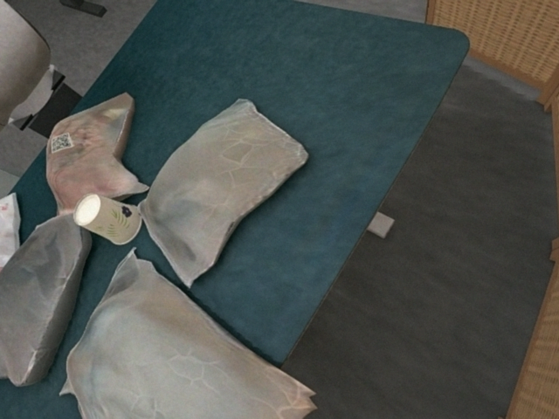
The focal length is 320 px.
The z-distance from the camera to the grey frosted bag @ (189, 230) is 464 mm.
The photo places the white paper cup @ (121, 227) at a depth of 506 mm.
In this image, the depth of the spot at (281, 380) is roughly 370 mm.
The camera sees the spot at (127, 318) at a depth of 430 mm.
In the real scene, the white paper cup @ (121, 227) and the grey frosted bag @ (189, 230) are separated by 129 mm, point to point.
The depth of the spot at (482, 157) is 1106 mm.
